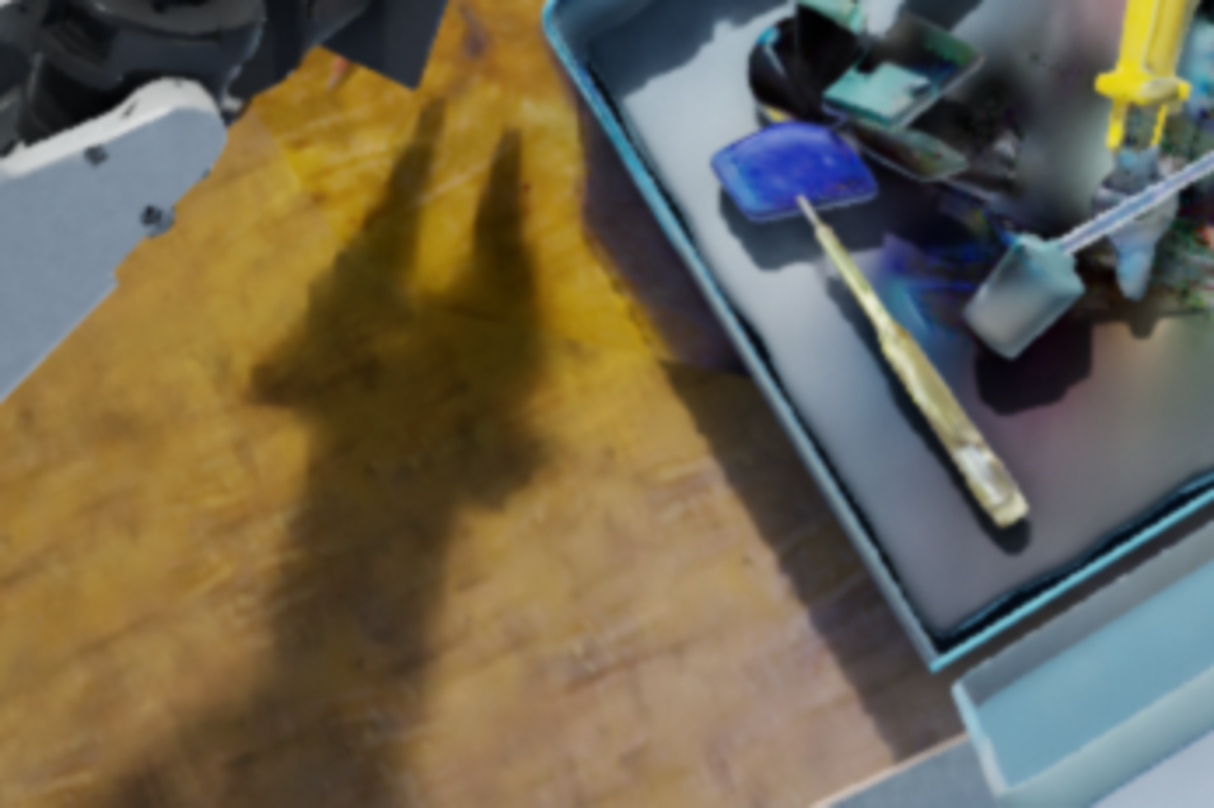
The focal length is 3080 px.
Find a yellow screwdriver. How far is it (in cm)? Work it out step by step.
Pixel: (960, 431)
Opposite edges: (799, 196), (1016, 520)
Span in the image = sqrt((1016 - 799)^2 + (520 - 196)^2) = 390 px
Physical span ≈ 14.5 cm
Distance from the camera = focal length * physical span / span in the image = 3080 * 14.5 / 390 = 114.5 cm
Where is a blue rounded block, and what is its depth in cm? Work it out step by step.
Pixel: (774, 162)
Opposite edges: (721, 182), (856, 155)
Span in the image = sqrt((856 - 721)^2 + (182 - 155)^2) = 138 px
Physical span ≈ 5.2 cm
Distance from the camera = focal length * physical span / span in the image = 3080 * 5.2 / 138 = 116.1 cm
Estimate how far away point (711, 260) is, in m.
1.174
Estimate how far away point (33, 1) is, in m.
0.952
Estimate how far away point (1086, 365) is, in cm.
116.1
